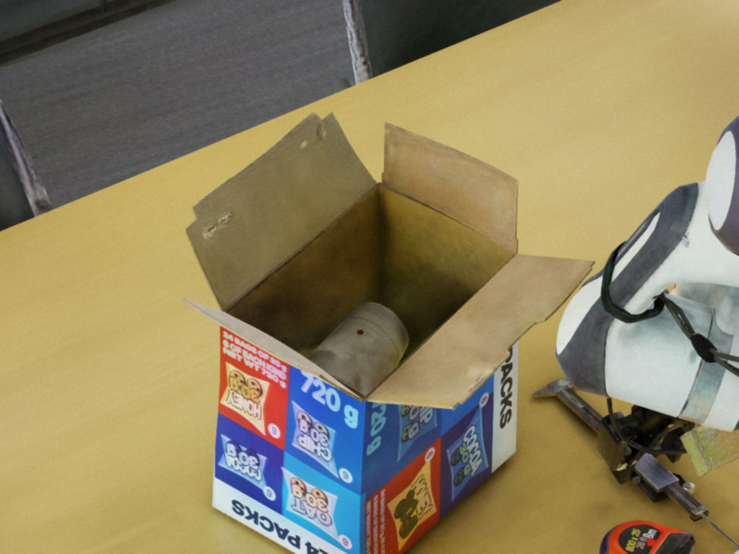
Please give distance of the grey metal caliper at pixel 652,471 from the open snack box at pixel 340,451. Answer: 0.3m
Tell me whether the spot at 187,189 is closer to the camera than the spot at 633,431. Return a boolean. Answer: False
Quick check: how far is the spot at 426,167 from the spot at 505,52? Answer: 0.7m
